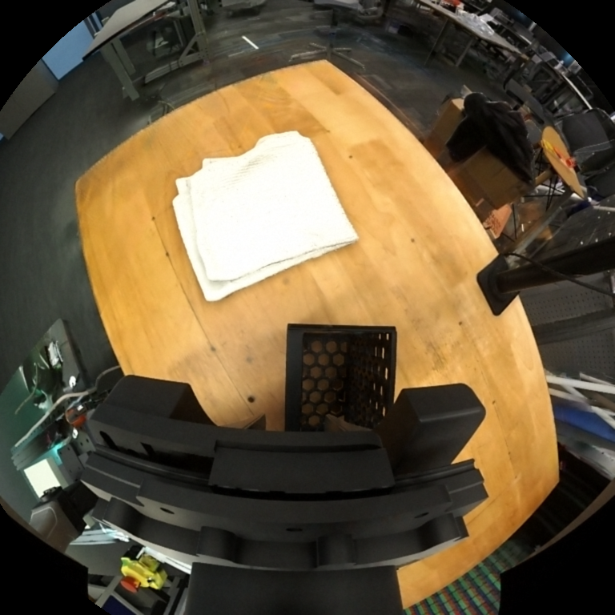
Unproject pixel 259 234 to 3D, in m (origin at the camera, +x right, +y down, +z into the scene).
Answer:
(-0.061, -0.092, 0.302)

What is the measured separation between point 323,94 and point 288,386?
49.2 cm

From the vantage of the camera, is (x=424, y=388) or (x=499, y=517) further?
(x=499, y=517)

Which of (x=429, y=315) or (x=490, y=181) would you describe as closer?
(x=429, y=315)

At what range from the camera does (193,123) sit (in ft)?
1.076

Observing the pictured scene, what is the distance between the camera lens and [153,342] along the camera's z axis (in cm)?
28.8

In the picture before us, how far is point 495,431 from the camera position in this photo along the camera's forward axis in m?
0.303

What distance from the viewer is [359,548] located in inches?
1.17

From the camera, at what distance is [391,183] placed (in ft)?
1.096

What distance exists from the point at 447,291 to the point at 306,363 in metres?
0.222

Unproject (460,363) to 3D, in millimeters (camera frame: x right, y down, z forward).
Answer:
(220, 80, 311)

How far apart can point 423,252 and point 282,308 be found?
0.692 ft

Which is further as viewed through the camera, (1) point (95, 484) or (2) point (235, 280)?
(2) point (235, 280)

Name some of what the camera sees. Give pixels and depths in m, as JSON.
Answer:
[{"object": "white cloth", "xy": [265, 219], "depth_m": 0.305}]

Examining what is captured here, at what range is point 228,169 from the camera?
0.299 m

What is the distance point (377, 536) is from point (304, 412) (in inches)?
10.65

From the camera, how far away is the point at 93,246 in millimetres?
294

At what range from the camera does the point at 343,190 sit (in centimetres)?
32.7
